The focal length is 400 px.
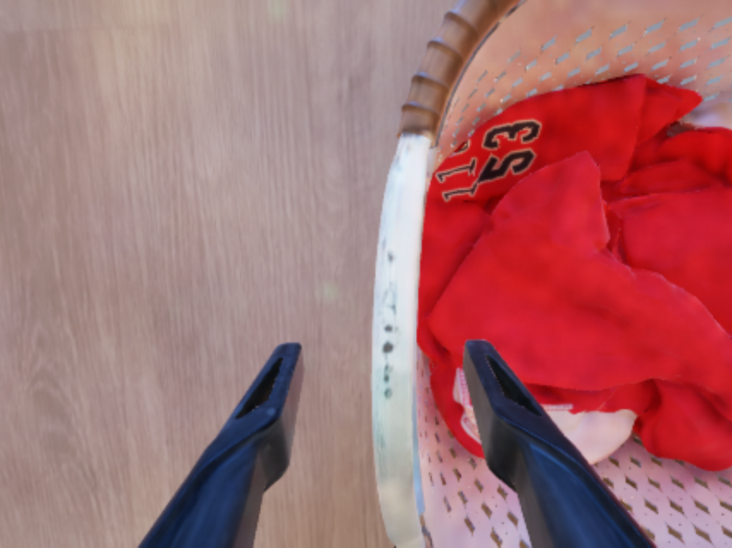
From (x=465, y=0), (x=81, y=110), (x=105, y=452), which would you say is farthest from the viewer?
(x=105, y=452)

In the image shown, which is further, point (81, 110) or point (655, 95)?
point (81, 110)

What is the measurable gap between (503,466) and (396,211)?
5.5 centimetres

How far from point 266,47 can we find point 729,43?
226mm

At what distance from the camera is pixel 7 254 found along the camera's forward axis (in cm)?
26.0

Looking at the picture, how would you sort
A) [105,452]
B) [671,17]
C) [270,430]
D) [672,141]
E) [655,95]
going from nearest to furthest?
[270,430], [671,17], [655,95], [672,141], [105,452]

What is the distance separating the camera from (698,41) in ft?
0.51

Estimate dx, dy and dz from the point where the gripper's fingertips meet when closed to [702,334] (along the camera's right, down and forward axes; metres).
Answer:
(0.137, 0.009, 0.073)

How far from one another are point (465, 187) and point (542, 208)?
5.7 cm

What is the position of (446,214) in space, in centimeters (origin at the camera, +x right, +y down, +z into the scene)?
(4.4, -3.2, 21.4)

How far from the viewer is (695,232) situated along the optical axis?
0.19 m

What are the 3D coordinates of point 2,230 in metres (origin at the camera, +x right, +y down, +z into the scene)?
(-0.232, -0.028, 0.258)

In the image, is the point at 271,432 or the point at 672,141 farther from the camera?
the point at 672,141

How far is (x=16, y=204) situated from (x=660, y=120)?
37.1 cm

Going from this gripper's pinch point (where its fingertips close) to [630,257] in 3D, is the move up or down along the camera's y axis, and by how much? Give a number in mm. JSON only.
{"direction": "up", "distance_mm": 25}

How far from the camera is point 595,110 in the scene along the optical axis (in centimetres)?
18.4

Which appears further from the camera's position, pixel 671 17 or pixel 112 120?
pixel 112 120

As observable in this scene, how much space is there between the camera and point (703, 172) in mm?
211

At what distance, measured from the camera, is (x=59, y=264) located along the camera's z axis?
26.0 cm

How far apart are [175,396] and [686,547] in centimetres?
28.7

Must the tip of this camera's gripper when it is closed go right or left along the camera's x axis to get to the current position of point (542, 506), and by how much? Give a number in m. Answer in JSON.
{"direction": "right", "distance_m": 0.020}

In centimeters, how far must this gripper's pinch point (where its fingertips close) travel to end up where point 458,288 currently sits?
12.1

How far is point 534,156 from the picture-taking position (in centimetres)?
20.9

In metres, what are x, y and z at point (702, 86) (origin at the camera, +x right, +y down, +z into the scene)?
(0.165, -0.092, 0.194)

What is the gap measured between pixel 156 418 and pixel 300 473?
0.342ft

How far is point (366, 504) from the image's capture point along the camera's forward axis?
0.28 m

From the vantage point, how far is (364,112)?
24.5cm
